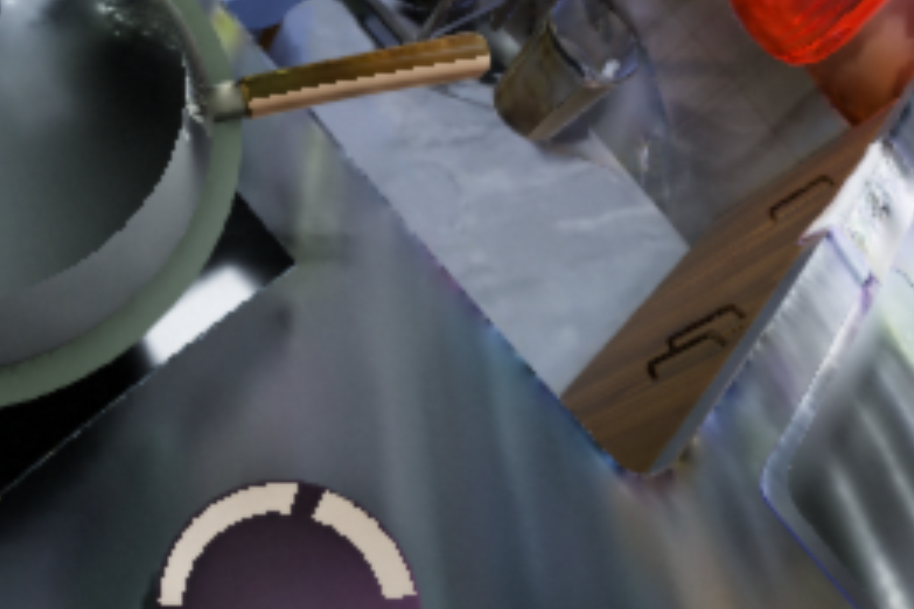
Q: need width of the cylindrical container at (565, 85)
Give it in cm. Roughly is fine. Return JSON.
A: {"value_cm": 21}
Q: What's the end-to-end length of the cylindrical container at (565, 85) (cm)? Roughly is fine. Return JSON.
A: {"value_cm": 37}
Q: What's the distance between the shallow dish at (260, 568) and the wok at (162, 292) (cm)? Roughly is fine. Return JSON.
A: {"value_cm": 21}
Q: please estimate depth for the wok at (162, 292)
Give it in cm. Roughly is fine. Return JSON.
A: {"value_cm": 43}
